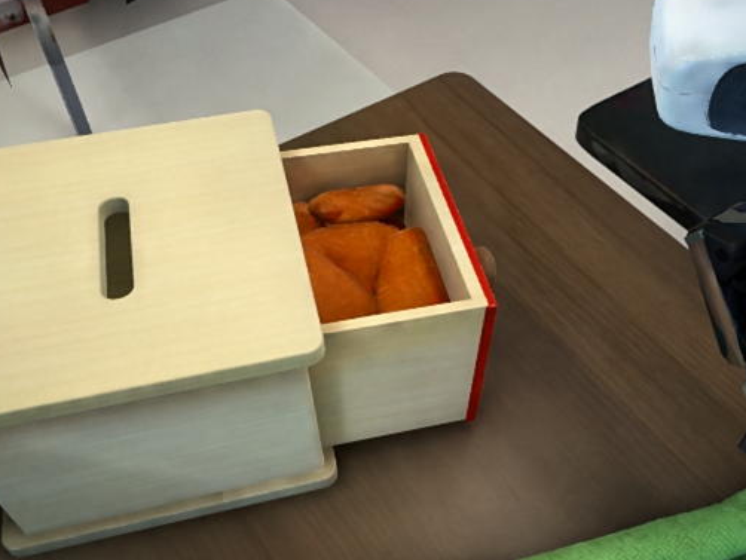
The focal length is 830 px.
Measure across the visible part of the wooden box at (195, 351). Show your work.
Real span: about 18.0 cm
Edges: (161, 123), (219, 512)
Span in pixels = sqrt((219 - 161)^2 + (512 - 123)^2) = 393 px
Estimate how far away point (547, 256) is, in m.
0.483
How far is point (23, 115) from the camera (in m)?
1.712
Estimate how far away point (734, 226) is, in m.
0.303
